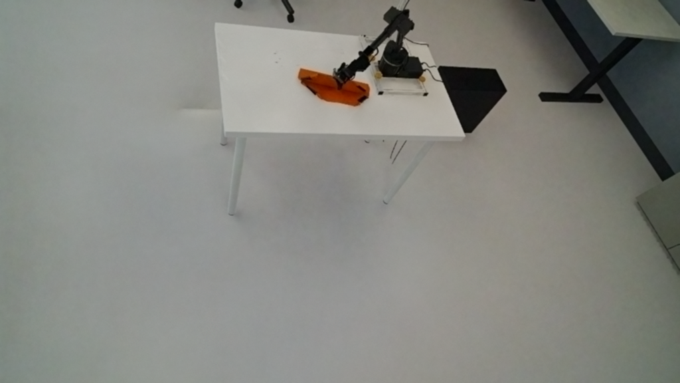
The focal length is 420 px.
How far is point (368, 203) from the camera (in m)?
2.378
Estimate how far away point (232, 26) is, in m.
1.744
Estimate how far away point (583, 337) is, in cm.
232.4
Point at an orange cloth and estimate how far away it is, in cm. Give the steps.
Location: (329, 87)
Endpoints: (300, 81), (368, 97)
Size in pixels = √((368 − 300)² + (97 − 81)²) = 70 px
Physical size ≈ 28.5 cm
Distance = focal length × physical size / size in pixels = 420 × 28.5 / 70 = 171.0 cm
